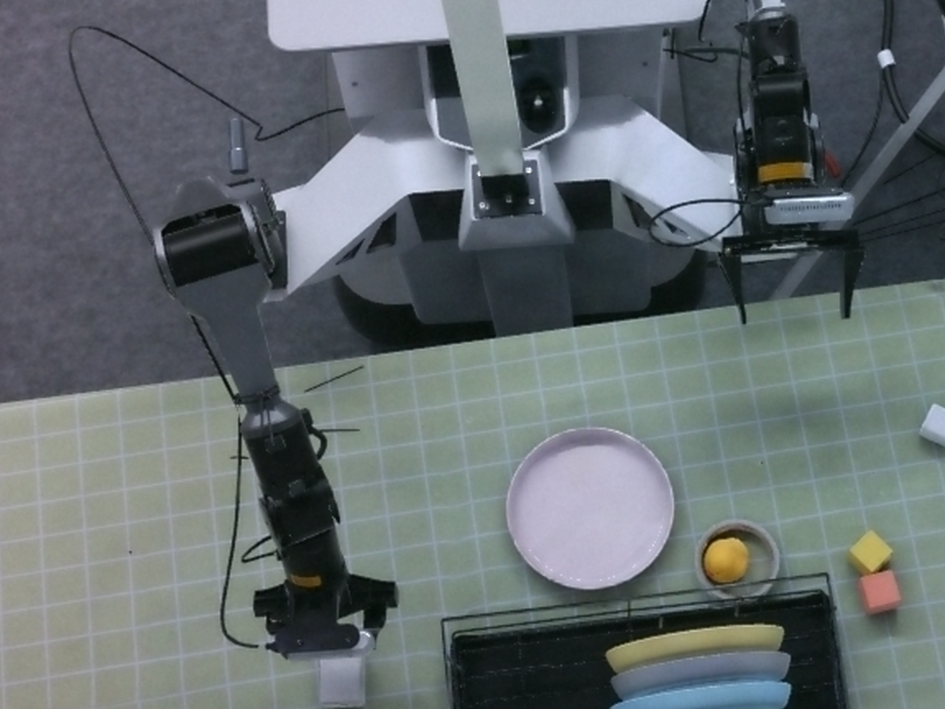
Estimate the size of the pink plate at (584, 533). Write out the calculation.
Actual size ~ 18.4 cm
Opposite edges: (506, 508), (673, 508)
Size in pixels = 673 - 506 = 167 px
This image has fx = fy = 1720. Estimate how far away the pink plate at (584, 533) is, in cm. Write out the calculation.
Depth = focal length * actual size / size in pixels = 1720 * 18.4 / 167 = 189.5 cm
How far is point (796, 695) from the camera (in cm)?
182.3
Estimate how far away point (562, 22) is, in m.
2.021
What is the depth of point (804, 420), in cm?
194.0
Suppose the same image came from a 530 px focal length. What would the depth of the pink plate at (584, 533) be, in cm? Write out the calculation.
Depth = focal length * actual size / size in pixels = 530 * 18.4 / 167 = 58.4 cm
